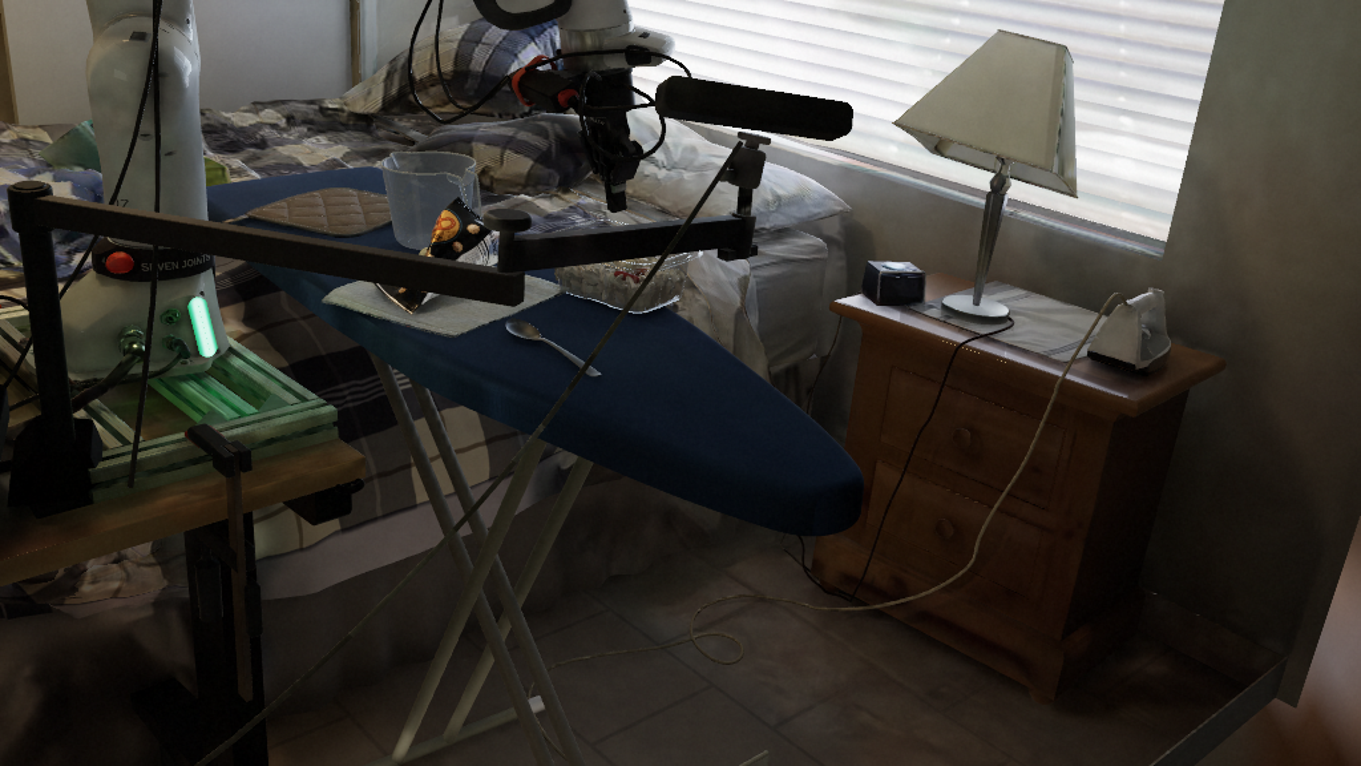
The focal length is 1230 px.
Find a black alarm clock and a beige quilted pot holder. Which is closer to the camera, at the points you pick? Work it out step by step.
Black alarm clock: pixel (903, 279), depth ~ 243.6 cm
Beige quilted pot holder: pixel (311, 212), depth ~ 187.4 cm
Comparison: 187.4 < 243.6
Answer: beige quilted pot holder
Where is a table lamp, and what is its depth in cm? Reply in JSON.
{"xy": [1013, 80], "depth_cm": 217.8}
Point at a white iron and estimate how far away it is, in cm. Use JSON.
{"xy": [1121, 330], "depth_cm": 216.5}
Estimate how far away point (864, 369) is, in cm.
250.1
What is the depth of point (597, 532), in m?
2.597
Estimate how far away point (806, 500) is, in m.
1.144
